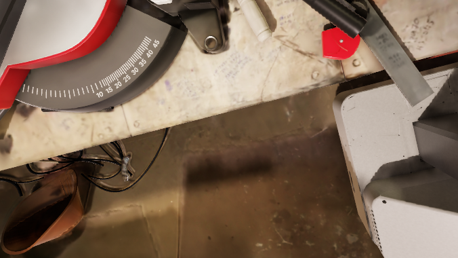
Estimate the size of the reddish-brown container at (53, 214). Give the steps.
Actual size ≈ 37.2 cm
Opposite edges: (0, 244), (79, 193)
Apparent size = √((79 − 0)² + (244 − 193)²) = 94 px
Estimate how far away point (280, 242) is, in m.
1.291
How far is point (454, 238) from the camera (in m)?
0.744
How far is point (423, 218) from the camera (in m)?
0.781
